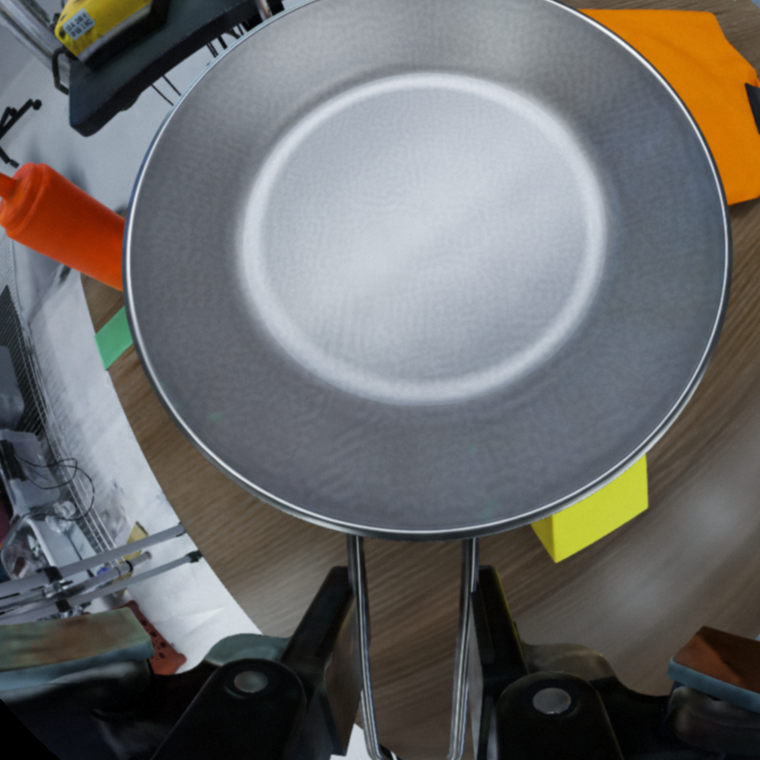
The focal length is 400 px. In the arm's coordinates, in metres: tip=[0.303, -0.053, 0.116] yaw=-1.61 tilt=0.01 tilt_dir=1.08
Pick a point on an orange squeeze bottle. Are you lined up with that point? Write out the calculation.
Orange squeeze bottle: at (46, 211)
Where the gripper would land: (429, 497)
Error right in the image ≈ -0.149 m
Error up in the image ≈ 0.106 m
Image right, in the arm's axes = (cos(yaw), sin(yaw)) = (cos(-1.61), sin(-1.61)) = (-0.039, -0.999)
Image up, in the arm's axes = (-sin(yaw), cos(yaw)) = (0.999, -0.039)
Move = error right × image right + error up × image up = -0.149 × (-0.039, -0.999) + 0.106 × (0.999, -0.039) = (0.112, 0.145) m
New position = tip + move = (0.303, -0.053) + (0.112, 0.145) = (0.415, 0.092) m
Length of the move = √(0.112² + 0.145²) = 0.183 m
Lined up (within 0.02 m)? 0.183 ≥ 0.02, so no
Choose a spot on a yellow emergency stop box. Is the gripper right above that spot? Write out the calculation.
Yellow emergency stop box: at (133, 10)
Where the gripper would land: (429, 497)
Error right in the image ≈ -0.204 m
Error up in the image ≈ 0.283 m
Image right, in the arm's axes = (cos(yaw), sin(yaw)) = (cos(-1.61), sin(-1.61)) = (-0.039, -0.999)
Image up, in the arm's axes = (-sin(yaw), cos(yaw)) = (0.999, -0.039)
Move = error right × image right + error up × image up = -0.204 × (-0.039, -0.999) + 0.283 × (0.999, -0.039) = (0.291, 0.193) m
New position = tip + move = (0.303, -0.053) + (0.291, 0.193) = (0.594, 0.140) m
Length of the move = √(0.291² + 0.193²) = 0.349 m
Lined up (within 0.02 m)? 0.349 ≥ 0.02, so no
